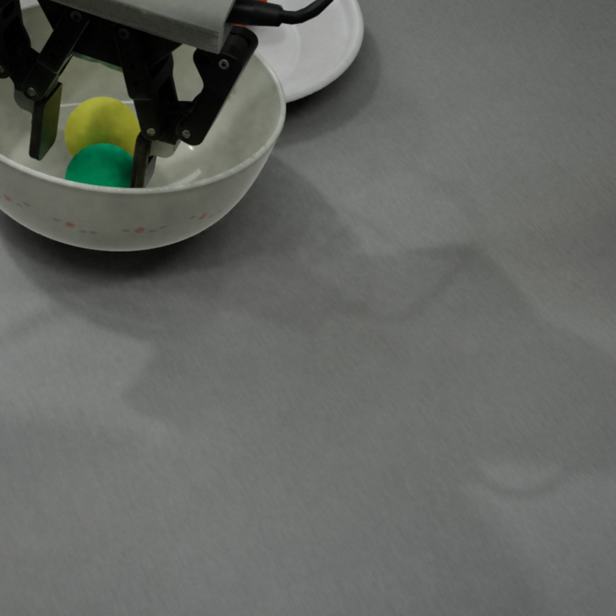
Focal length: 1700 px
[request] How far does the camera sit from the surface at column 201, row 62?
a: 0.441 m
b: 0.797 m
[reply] b
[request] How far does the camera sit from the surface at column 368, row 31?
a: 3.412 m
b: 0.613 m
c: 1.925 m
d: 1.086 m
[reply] d
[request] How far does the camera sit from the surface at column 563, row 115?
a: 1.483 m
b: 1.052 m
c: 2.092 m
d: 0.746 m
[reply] b
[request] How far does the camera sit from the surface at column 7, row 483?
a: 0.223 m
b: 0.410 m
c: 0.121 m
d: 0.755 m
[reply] d
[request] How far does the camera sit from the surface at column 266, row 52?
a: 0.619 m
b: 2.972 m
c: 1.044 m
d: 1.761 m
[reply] c
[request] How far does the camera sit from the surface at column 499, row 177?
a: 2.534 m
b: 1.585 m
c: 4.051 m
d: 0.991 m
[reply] d
